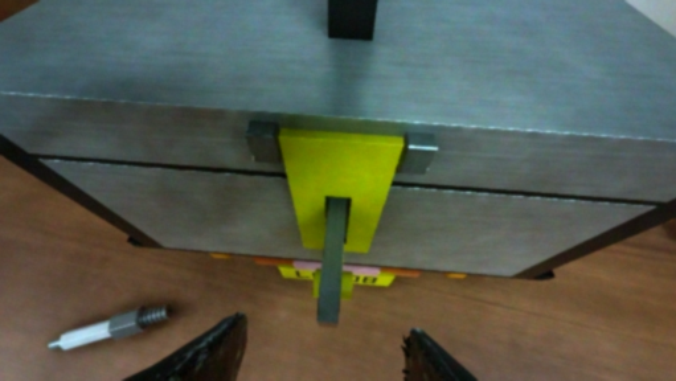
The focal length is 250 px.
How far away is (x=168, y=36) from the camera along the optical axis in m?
0.077

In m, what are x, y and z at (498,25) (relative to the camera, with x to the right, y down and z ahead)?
(0.055, -0.057, 0.087)

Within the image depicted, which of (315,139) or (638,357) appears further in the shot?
(638,357)

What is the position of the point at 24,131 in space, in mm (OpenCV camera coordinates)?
(-88, -17, 71)

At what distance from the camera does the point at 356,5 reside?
7.1 centimetres

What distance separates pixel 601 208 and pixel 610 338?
196mm

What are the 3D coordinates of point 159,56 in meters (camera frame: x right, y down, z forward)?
(-0.050, -0.038, 0.071)

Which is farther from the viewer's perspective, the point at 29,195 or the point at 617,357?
the point at 29,195

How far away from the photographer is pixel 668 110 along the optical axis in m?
0.063

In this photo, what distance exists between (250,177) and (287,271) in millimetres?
127

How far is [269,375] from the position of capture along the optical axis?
173mm

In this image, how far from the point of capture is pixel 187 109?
0.060 meters

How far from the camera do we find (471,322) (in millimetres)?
194

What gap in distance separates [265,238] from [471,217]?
0.090 meters

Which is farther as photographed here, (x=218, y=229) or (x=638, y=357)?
(x=638, y=357)

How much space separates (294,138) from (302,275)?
0.158m

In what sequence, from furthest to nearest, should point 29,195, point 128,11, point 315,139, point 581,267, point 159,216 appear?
point 29,195 → point 581,267 → point 159,216 → point 128,11 → point 315,139

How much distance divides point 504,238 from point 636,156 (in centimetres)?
5.0

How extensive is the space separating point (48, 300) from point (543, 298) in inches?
15.39

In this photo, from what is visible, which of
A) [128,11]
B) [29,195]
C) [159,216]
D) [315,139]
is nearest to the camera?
[315,139]

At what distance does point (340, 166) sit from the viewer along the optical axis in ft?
0.221

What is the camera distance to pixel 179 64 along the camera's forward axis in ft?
0.226

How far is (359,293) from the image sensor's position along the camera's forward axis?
20.4 centimetres
